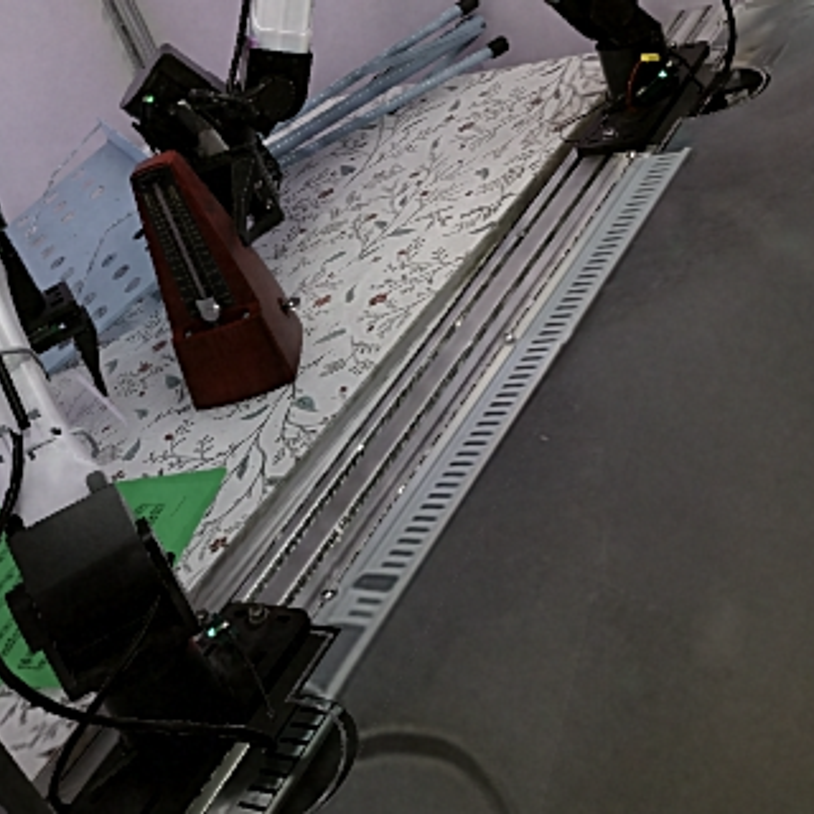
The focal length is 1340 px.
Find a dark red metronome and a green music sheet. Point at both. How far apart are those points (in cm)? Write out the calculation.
Dark red metronome: pixel (204, 286), depth: about 108.6 cm
Green music sheet: pixel (184, 535), depth: about 97.1 cm
Offset in the image plane: about 19.1 cm
Depth offset = 108.6 - 97.1 = 11.5 cm
Straight-line distance = sqrt(offset in the image plane^2 + depth offset^2) = sqrt(19.1^2 + 11.5^2) = 22.3 cm
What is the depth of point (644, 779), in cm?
63.3
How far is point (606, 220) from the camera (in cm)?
111.2
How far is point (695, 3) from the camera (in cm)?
142.8
